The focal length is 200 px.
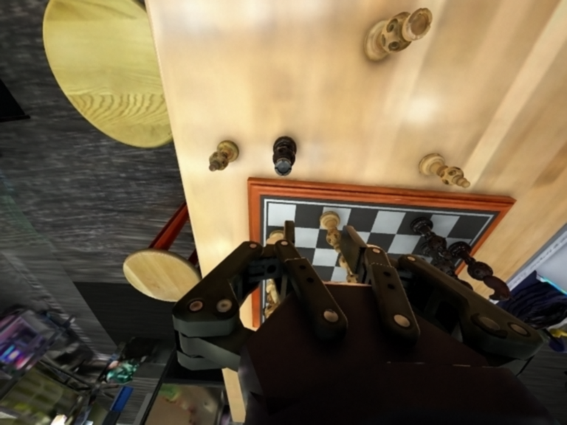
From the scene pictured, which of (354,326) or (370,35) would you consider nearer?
(354,326)

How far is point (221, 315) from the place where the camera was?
0.071m

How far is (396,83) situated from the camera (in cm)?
22.3

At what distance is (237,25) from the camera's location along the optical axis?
20.2 centimetres

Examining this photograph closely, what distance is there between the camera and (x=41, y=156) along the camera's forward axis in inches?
51.32

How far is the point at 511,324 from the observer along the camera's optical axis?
78 mm

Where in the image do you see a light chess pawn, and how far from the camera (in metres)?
(449, 177), 0.228 metres

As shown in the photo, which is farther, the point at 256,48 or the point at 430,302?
the point at 256,48

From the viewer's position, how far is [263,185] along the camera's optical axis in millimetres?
277

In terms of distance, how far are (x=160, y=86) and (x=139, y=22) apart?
0.118 meters

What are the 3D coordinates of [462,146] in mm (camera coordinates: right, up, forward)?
(228, 84, 257)

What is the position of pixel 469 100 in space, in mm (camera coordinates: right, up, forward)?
(213, 128, 230)

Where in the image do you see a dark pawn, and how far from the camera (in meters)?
[435,246], 0.255 meters

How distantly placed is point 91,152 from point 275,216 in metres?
1.616

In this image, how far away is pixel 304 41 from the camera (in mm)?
207

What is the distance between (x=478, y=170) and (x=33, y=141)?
82.70 inches

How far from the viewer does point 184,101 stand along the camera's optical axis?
9.41 inches

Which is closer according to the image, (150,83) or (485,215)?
(485,215)

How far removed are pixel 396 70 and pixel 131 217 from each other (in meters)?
1.870
